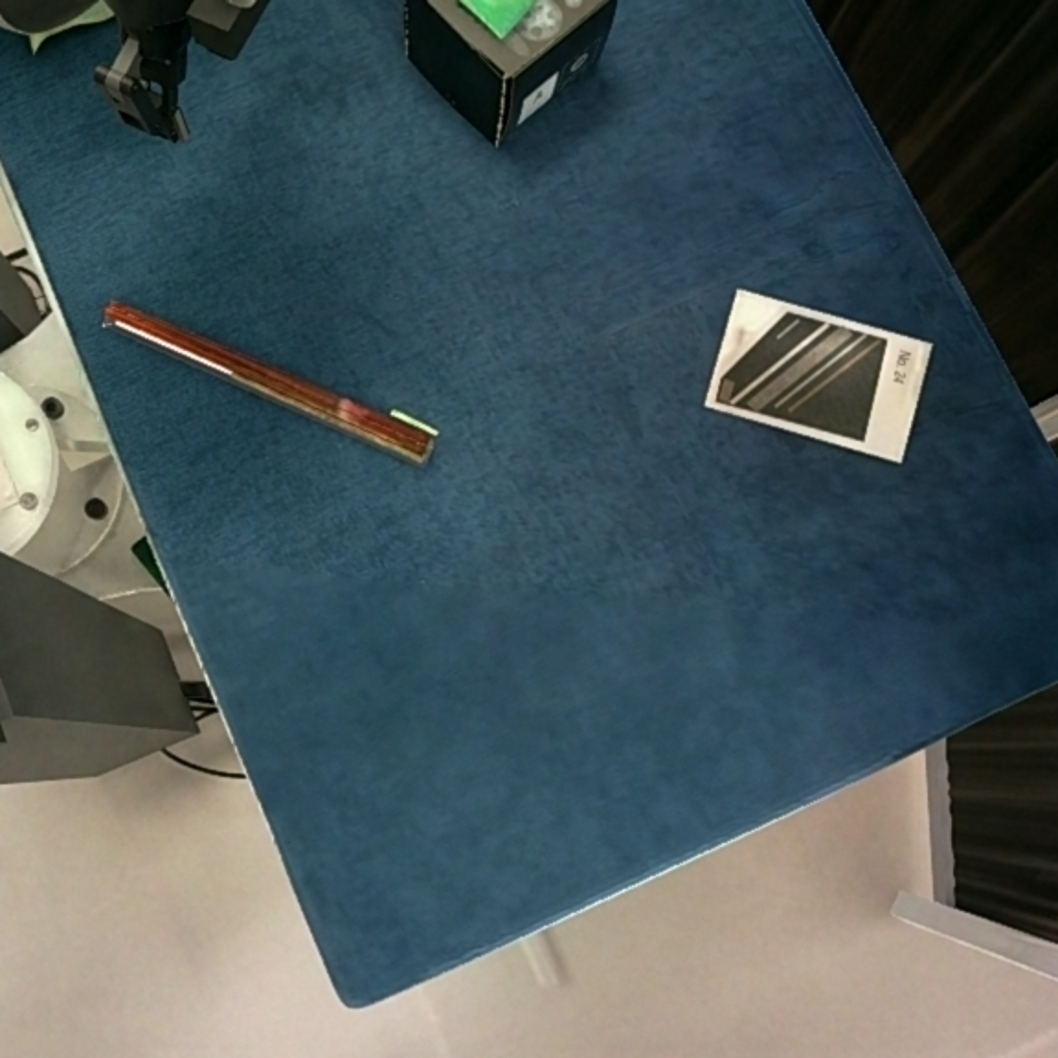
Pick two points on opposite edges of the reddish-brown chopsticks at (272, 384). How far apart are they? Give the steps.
True size ≈ 24.7 cm
Edges: (106, 310), (429, 454)
Size in pixels = √((429 - 106)² + (454 - 310)²) = 354 px
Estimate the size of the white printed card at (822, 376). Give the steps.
True size ≈ 13.8 cm
Edges: (721, 348), (916, 403)
Size in pixels = √((916 - 721)² + (403 - 348)²) = 203 px
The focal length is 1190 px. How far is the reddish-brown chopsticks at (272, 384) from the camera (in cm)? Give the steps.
Depth = focal length · true size / size in pixels = 1190 · 24.7 / 354 = 83.0 cm
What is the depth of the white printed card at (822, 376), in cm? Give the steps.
Depth = focal length · true size / size in pixels = 1190 · 13.8 / 203 = 80.9 cm
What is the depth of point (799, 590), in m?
0.799
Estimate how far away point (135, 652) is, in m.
1.280
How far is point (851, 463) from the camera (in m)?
0.815
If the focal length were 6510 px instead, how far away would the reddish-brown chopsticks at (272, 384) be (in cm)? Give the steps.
Depth = focal length · true size / size in pixels = 6510 · 24.7 / 354 = 454.2 cm
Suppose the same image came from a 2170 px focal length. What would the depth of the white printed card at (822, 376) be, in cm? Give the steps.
Depth = focal length · true size / size in pixels = 2170 · 13.8 / 203 = 147.5 cm
